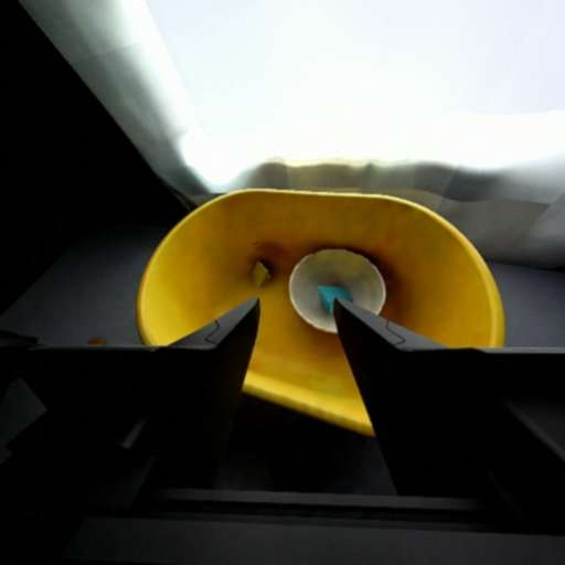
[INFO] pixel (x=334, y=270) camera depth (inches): 11.2
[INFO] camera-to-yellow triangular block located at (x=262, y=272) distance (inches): 11.8
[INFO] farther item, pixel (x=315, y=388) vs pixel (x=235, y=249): pixel (x=235, y=249)
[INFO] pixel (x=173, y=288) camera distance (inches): 8.4
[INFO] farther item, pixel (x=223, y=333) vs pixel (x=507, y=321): pixel (x=507, y=321)
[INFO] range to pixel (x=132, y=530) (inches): 0.9
